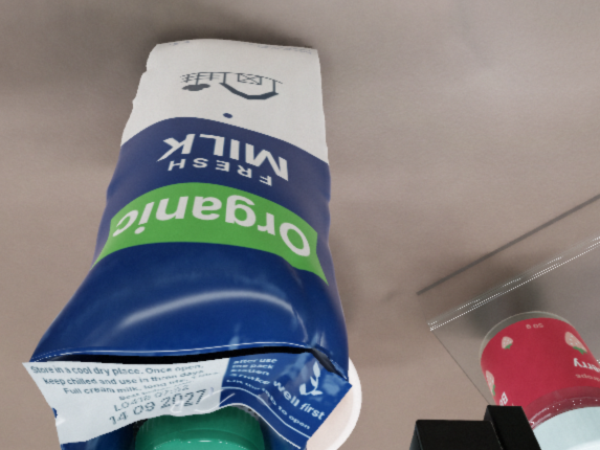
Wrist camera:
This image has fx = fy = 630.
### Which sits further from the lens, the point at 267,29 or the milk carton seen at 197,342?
the point at 267,29

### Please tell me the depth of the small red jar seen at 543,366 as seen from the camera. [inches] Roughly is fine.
12 in

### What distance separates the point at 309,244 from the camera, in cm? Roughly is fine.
14 cm

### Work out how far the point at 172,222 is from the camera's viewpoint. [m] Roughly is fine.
0.13 m

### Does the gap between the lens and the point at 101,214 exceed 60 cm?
no

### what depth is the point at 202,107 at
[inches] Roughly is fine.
7 in

